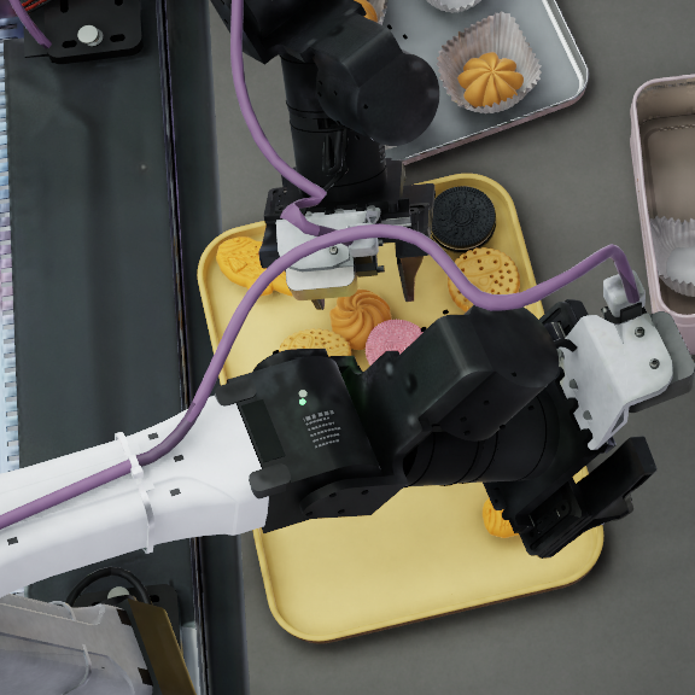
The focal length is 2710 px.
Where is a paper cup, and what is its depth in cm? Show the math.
Location: (451, 56)
Edge pixels: (446, 91), (529, 43)
Size in the image = √((529 - 446)² + (91 - 43)²) = 96 px
Real size ≈ 6.6 cm
Distance = focal length × real size / size in the image = 2710 × 6.6 / 96 = 186.3 cm
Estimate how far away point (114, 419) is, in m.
1.849
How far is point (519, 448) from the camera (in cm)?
147.8
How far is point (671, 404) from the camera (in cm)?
179.8
